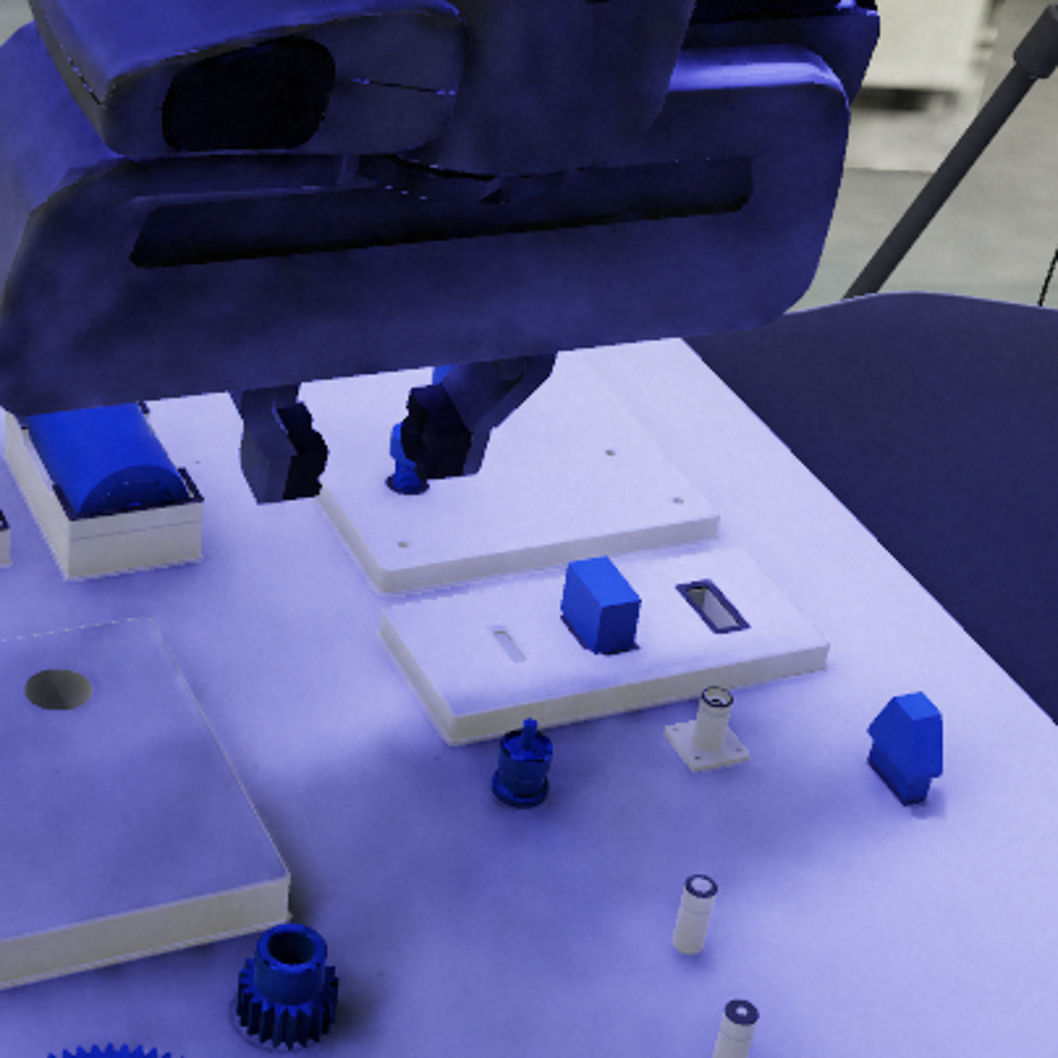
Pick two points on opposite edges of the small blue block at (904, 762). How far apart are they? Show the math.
Actual size: about 3.0 cm
Edges: (904, 694), (904, 805)
Size in the image = 805 - 694 = 111 px
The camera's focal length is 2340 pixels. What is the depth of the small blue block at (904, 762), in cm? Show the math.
Depth = focal length * actual size / size in the image = 2340 * 3.0 / 111 = 63.2 cm
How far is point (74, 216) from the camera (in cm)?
44.2
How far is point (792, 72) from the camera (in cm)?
50.2
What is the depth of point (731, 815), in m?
0.599
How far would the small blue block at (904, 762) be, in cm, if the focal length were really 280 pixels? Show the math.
Depth = focal length * actual size / size in the image = 280 * 3.0 / 111 = 7.6 cm
